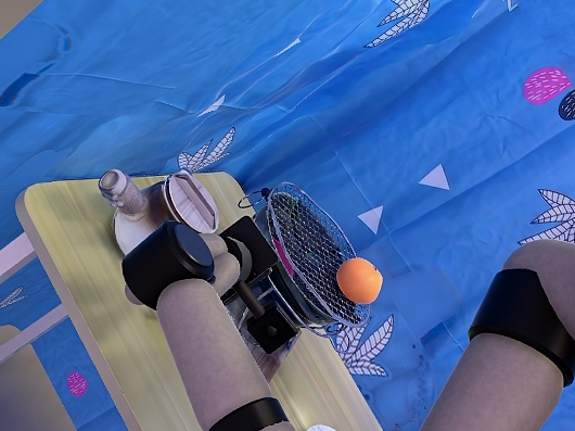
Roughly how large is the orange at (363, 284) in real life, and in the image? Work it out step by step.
Real span: about 7.4 cm
Edge pixels: (342, 263), (376, 297)
Span in pixels = sqrt((376 - 342)^2 + (297 - 263)^2) = 48 px
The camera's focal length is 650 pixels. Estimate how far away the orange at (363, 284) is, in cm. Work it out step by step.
Distance = focal length * real span / span in pixels = 650 * 7.4 / 48 = 100.2 cm
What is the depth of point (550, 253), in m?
0.529
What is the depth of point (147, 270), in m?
0.551
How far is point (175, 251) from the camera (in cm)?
54.7
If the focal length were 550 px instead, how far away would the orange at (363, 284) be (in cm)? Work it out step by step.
Distance = focal length * real span / span in pixels = 550 * 7.4 / 48 = 84.8 cm
